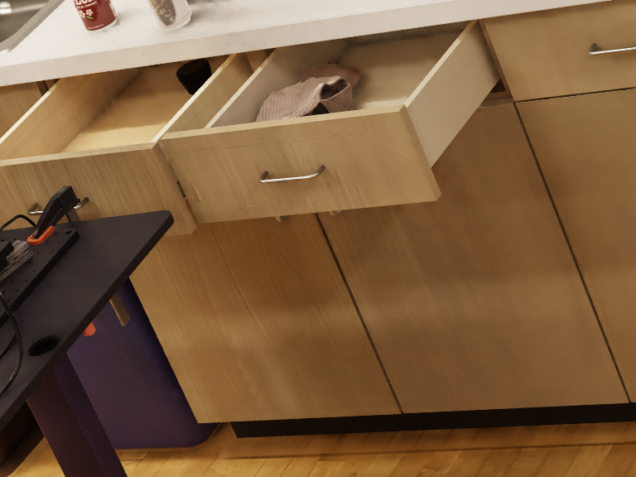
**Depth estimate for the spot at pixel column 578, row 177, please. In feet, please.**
13.6 ft

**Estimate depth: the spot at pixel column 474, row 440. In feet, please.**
15.2 ft

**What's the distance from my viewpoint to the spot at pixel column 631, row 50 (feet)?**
12.9 ft

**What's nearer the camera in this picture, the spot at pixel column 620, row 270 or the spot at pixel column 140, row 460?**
the spot at pixel column 620, row 270

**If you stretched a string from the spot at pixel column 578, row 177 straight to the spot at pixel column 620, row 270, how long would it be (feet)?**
0.6 ft

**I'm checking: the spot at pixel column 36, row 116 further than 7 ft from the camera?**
yes

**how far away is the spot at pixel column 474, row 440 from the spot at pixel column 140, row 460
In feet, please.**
2.3 ft

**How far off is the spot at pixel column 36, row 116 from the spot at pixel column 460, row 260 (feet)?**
2.4 ft

